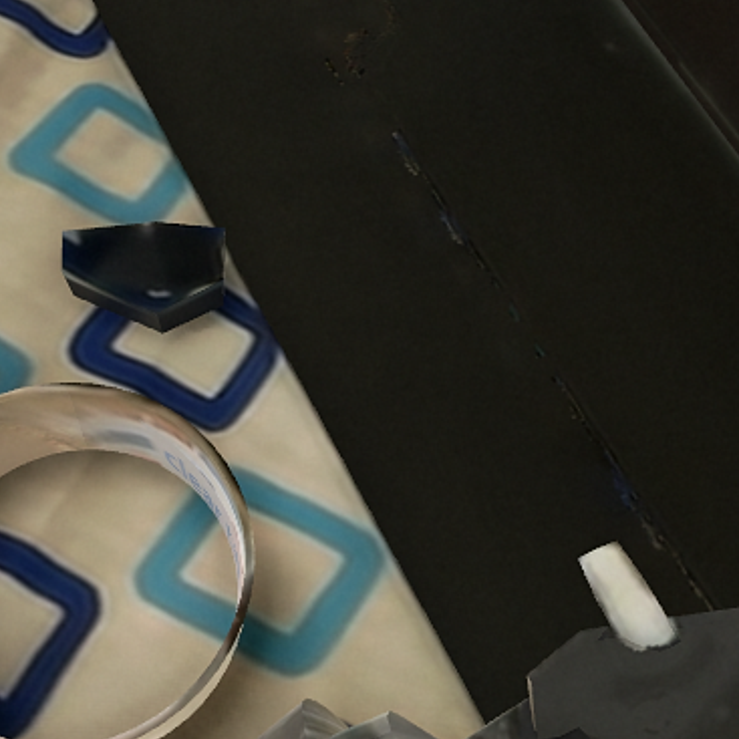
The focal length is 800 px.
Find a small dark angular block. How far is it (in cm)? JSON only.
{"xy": [145, 262], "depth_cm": 21.9}
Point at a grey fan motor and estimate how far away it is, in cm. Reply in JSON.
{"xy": [691, 711], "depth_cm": 12.6}
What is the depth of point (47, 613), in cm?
19.7
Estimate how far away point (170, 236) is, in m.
0.223
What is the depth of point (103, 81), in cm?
25.7
